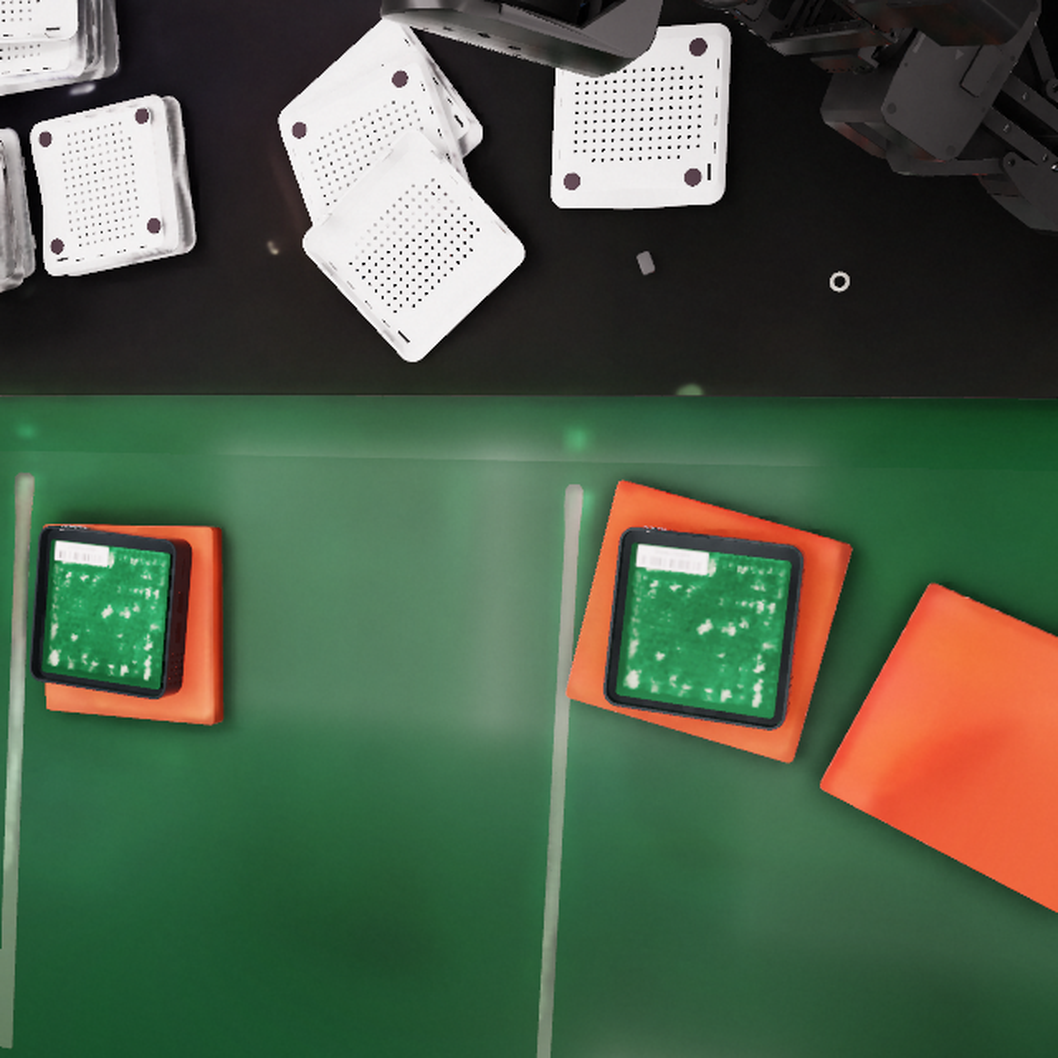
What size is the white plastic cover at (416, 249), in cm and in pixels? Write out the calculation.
Actual size ≈ 10.2 cm
Opposite edges: (353, 183), (473, 309)
Size in the image = √((473 − 353)² + (309 − 183)²) = 174 px
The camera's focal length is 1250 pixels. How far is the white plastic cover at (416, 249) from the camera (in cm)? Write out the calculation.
Distance = focal length × actual size / size in the image = 1250 × 10.2 / 174 = 73.3 cm
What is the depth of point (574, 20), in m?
0.491
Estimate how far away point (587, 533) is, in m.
0.742
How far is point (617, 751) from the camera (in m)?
0.739
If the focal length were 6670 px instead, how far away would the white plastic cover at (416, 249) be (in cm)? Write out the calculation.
Distance = focal length × actual size / size in the image = 6670 × 10.2 / 174 = 391.0 cm
